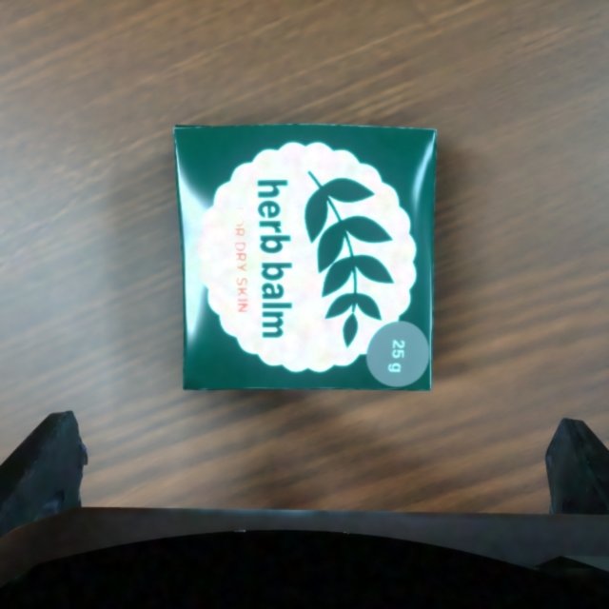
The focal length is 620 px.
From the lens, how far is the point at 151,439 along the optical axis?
0.18m

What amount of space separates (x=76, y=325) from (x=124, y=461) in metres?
0.04

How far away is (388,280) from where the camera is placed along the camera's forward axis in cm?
14.8

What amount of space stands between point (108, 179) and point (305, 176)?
0.06m

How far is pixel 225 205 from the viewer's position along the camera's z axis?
14.6 cm

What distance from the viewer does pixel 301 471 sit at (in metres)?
0.18

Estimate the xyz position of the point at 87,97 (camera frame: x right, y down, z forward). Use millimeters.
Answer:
(-60, -57, 170)

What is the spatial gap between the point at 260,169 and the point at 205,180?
1.3 cm

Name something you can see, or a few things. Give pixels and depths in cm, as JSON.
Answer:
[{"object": "small dark green box", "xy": [358, 210], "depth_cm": 14.6}]

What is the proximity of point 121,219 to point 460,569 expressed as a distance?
0.17 metres

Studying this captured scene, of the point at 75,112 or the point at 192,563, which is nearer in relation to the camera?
the point at 192,563

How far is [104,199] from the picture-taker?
0.17m

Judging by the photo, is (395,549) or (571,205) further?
(571,205)

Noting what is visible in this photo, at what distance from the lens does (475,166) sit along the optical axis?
0.17 metres

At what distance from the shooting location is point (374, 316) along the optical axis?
0.15 meters

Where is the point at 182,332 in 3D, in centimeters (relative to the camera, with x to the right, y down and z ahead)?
(-3.5, 0.8, 17.6)

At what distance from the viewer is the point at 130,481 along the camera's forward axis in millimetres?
181
